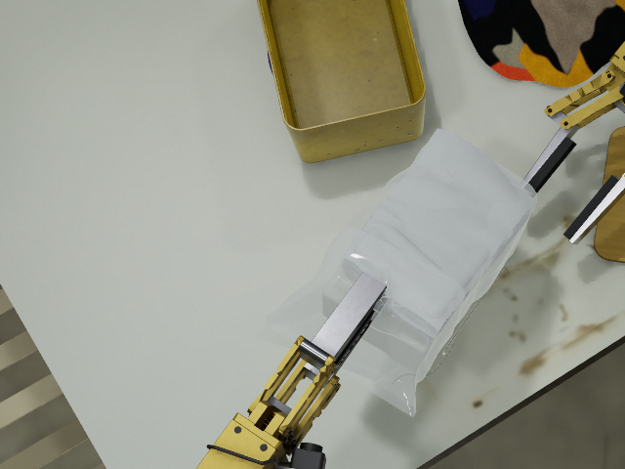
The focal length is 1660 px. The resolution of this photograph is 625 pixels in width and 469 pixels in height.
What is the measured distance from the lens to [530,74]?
155.6 centimetres

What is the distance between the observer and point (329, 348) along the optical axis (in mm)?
1235

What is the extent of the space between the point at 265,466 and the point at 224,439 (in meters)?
0.036

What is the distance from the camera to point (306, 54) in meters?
1.583

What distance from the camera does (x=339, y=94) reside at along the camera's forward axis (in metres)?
1.568

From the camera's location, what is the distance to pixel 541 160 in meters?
1.454

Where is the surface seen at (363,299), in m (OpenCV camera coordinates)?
(0.039, 0.049, 1.250)

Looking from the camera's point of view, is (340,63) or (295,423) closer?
(295,423)

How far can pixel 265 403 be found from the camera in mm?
1207

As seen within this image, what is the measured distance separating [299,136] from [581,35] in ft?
0.975

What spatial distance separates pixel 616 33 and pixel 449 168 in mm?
287

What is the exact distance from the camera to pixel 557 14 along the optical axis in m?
1.572

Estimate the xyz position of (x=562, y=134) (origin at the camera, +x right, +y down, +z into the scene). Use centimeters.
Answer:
(21.8, -8.7, 144.9)

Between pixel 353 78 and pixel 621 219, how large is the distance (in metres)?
0.284

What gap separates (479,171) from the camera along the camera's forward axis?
1376mm

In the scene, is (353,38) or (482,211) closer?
(482,211)

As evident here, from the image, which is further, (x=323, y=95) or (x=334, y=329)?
(x=323, y=95)
